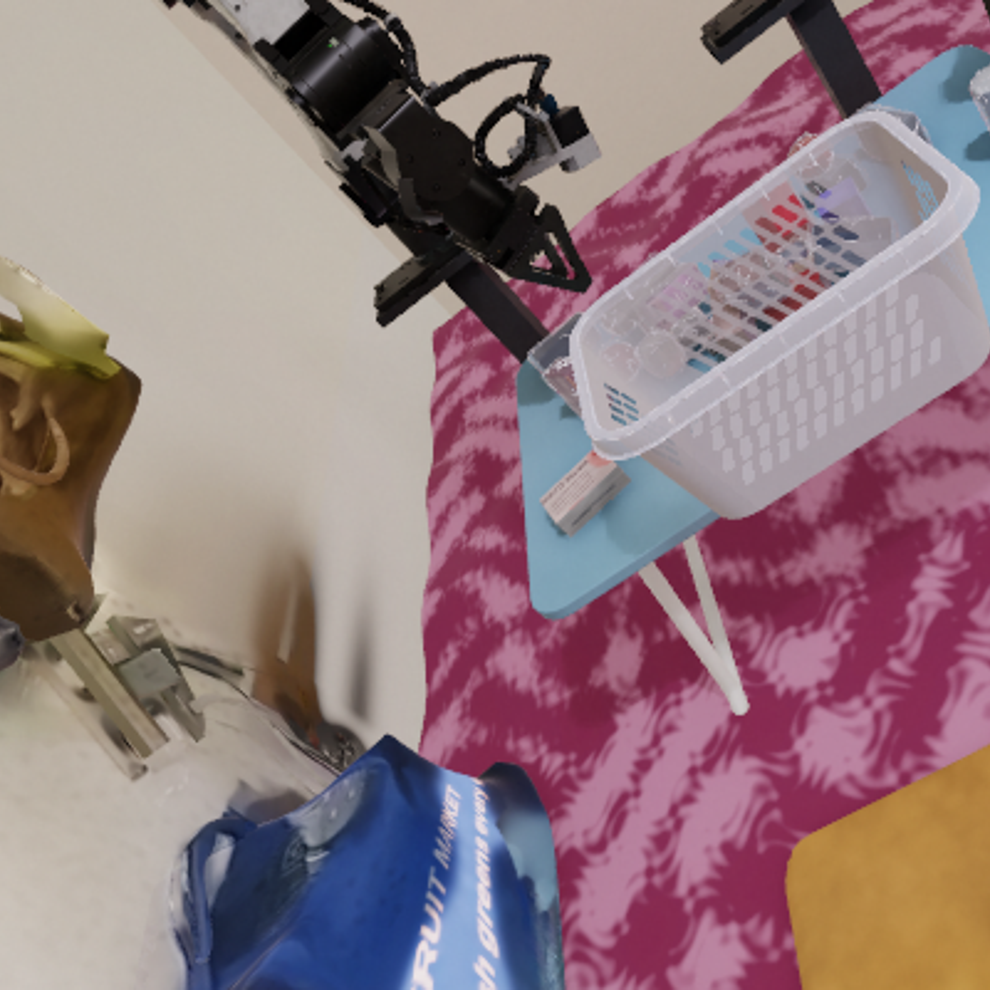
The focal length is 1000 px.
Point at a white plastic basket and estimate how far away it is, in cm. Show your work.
Pixel: (830, 389)
Endpoints: (616, 460), (979, 192)
Size in the image = √((979 − 616)² + (460 − 192)²) = 451 px
True size ≈ 26.9 cm
Depth = focal length × true size / size in the image = 1000 × 26.9 / 451 = 59.6 cm
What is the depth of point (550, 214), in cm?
81.0
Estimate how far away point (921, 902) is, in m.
0.705
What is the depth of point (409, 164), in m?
0.707
